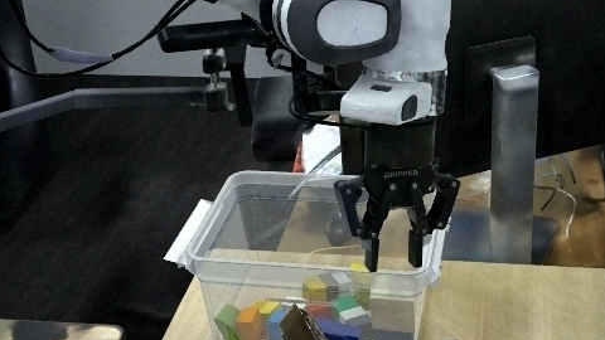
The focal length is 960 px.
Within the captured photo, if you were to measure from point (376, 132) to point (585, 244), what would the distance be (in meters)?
0.826

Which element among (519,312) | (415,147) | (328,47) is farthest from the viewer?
(519,312)

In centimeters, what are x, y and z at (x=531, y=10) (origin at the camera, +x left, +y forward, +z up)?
(-36.1, 150.4, 25.2)

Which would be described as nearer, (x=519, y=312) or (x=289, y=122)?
(x=519, y=312)

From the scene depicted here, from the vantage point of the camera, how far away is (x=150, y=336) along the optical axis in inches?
106.39

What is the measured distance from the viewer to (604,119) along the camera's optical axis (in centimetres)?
165.1

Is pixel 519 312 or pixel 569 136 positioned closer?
pixel 519 312

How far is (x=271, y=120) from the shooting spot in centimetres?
276.0

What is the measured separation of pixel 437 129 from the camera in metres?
1.529

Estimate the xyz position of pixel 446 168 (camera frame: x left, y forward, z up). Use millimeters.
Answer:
(-242, 1603, 3)

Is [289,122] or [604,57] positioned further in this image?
[289,122]

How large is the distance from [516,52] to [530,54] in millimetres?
27

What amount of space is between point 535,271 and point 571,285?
58 millimetres

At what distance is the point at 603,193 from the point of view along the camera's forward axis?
1.830 m

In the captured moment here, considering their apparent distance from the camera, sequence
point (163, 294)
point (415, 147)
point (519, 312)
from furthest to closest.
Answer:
point (163, 294) → point (519, 312) → point (415, 147)

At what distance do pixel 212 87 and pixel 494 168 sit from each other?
0.466m

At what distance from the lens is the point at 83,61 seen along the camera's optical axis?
3.028 ft

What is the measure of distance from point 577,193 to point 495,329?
643 mm

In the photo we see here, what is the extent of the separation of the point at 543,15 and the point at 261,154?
1.269 m

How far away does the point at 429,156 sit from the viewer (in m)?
0.998

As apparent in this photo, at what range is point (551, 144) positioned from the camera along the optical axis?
1.640 metres

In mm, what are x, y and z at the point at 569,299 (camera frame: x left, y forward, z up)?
(-371, 1325, -180)

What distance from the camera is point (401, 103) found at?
92.4cm
